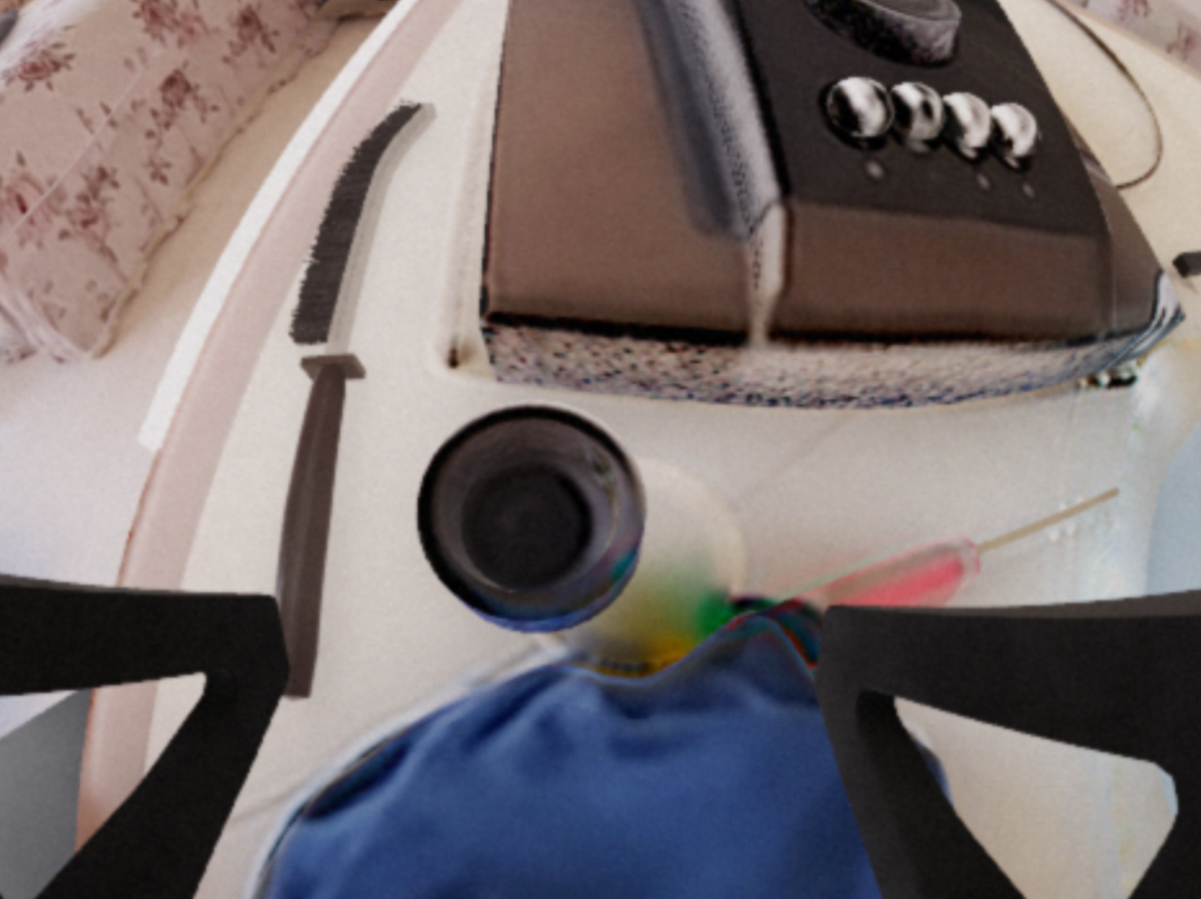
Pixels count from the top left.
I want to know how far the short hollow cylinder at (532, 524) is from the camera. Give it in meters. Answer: About 0.144 meters
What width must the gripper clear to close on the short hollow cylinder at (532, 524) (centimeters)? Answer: About 5.6 centimeters
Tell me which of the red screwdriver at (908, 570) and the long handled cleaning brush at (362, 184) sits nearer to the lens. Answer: The red screwdriver
